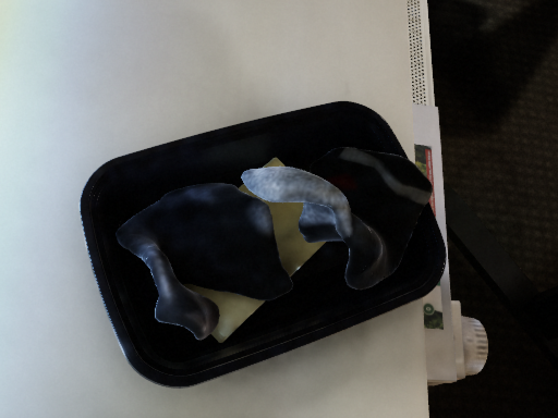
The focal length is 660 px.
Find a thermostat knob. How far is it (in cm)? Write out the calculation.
Position in the image: (478, 348)
Edge pixels: (473, 318), (477, 373)
Size in pixels = √((477 − 473)² + (373 − 318)²) = 55 px
True size ≈ 5.6 cm
Distance from the camera = focal length × true size / size in pixels = 660 × 5.6 / 55 = 67.2 cm
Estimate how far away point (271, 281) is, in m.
0.410
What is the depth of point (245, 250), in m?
0.404
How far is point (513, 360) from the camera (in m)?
1.335
